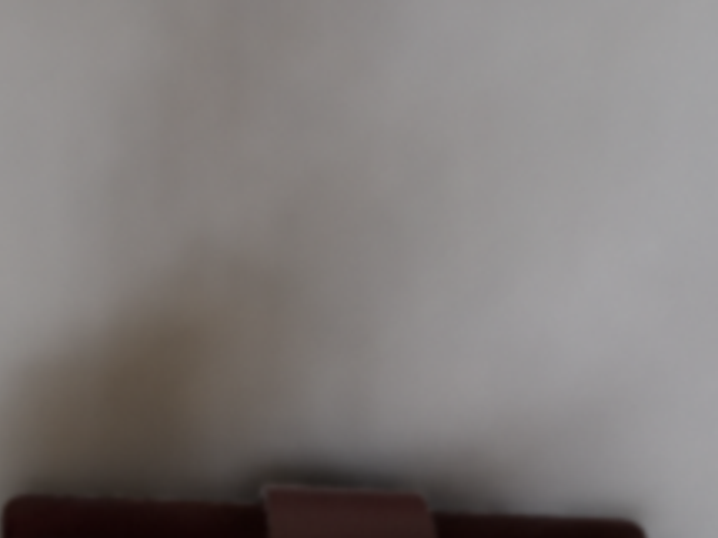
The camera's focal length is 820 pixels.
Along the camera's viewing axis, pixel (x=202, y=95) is 11.7 centimeters out.
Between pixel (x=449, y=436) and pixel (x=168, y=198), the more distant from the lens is pixel (x=449, y=436).
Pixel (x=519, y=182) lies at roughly 13.2 centimeters from the camera.
